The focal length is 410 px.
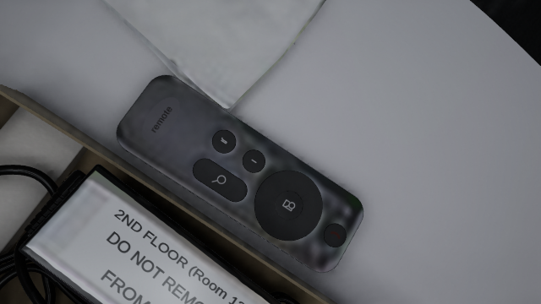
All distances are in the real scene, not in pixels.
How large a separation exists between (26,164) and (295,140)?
5.51 inches

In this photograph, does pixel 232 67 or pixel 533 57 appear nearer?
pixel 232 67

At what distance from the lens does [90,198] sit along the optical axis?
16.7 centimetres

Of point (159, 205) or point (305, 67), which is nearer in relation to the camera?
point (159, 205)

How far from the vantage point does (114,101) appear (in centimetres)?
22.2

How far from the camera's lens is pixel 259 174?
22.4cm

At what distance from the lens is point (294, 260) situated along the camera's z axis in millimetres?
228

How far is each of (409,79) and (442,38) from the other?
0.039 meters

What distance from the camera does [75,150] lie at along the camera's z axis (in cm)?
20.3

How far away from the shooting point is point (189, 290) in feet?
0.547

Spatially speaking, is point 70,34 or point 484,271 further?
point 484,271

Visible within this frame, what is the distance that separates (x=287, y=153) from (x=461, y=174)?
114mm

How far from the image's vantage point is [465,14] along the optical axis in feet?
0.891

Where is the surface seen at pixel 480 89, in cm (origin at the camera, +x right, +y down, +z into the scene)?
(13.7, -4.1, 26.6)

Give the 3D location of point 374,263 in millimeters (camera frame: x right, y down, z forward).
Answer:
(60, 65, 236)

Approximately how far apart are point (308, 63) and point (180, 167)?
9.8cm

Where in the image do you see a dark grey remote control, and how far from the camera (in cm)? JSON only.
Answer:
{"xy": [231, 163], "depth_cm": 22.2}

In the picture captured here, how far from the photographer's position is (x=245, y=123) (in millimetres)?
227
